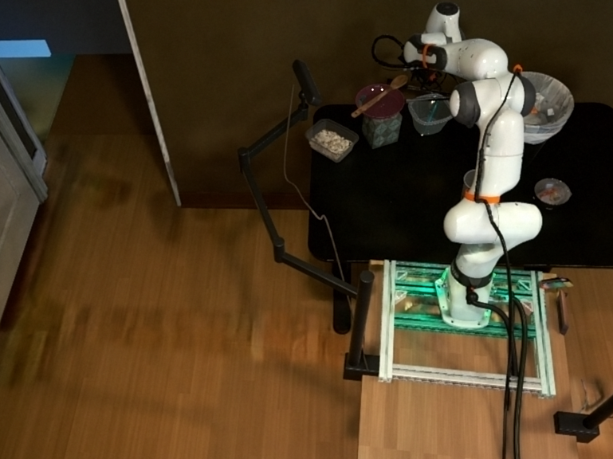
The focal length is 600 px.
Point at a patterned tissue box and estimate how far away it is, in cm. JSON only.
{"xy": [386, 131], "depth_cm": 234.7}
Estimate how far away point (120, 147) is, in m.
3.527
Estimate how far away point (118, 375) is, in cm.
278.2
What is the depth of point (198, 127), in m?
2.767
